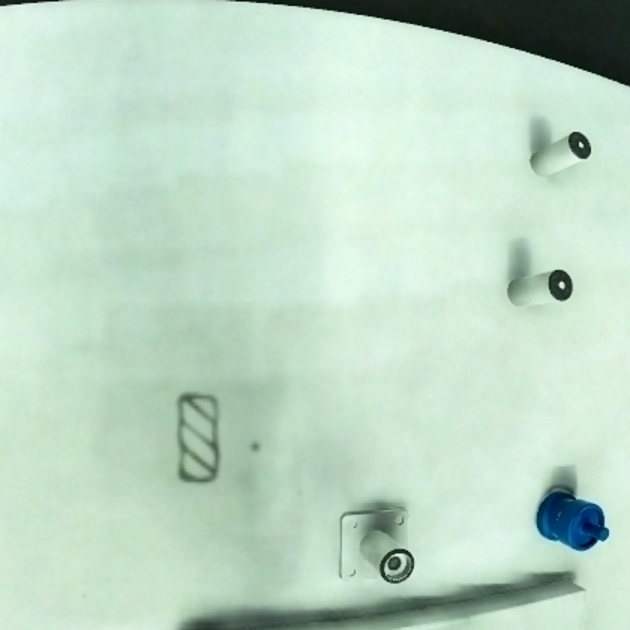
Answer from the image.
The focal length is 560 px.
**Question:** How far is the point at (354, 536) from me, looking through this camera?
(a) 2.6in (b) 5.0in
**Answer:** (b)

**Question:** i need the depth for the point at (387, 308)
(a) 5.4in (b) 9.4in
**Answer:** (a)

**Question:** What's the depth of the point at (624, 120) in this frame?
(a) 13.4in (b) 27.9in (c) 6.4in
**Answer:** (c)

